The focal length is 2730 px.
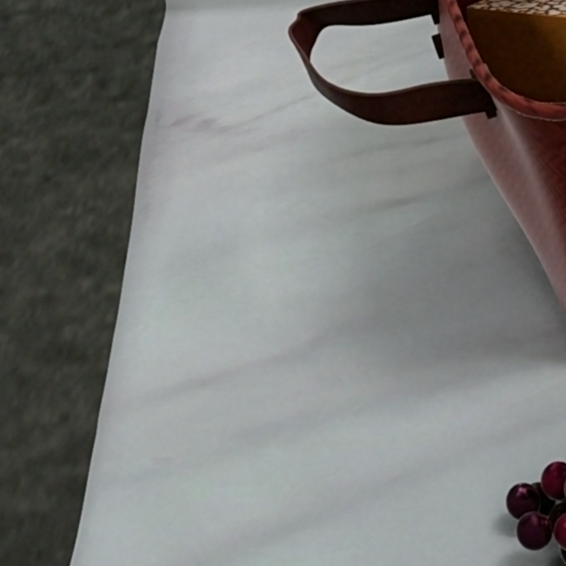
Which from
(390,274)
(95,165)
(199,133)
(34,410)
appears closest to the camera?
(390,274)

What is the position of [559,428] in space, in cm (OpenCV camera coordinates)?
(13.5, 7.1, 133.4)

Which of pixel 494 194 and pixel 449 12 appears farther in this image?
pixel 494 194

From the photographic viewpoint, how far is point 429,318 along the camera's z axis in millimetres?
1422

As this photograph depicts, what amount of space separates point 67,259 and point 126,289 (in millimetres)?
1337

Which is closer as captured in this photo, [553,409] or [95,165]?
[553,409]

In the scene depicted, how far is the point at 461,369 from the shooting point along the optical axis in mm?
1382

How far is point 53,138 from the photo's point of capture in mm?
3006

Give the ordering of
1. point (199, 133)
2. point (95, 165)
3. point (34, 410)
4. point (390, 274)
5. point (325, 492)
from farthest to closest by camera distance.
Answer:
point (95, 165) > point (34, 410) > point (199, 133) > point (390, 274) > point (325, 492)

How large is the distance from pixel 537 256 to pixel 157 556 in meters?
0.280

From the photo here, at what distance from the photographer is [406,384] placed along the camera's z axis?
1.378 metres

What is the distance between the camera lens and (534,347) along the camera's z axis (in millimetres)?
1390

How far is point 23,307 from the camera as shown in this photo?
9.017ft

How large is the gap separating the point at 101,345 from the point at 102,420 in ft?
4.247

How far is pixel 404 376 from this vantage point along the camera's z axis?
138.4 cm

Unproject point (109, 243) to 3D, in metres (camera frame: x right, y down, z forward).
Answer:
(-0.179, -0.041, 2.823)

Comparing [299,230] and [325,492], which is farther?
[299,230]

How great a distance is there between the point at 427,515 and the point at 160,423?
0.160 meters

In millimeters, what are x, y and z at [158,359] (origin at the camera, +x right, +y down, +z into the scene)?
(-65, 40, 1423)

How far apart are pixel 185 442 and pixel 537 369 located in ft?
0.593

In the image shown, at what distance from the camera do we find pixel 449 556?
1.268 m

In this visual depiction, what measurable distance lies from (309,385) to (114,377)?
104 millimetres

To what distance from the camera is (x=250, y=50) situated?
1.670 m
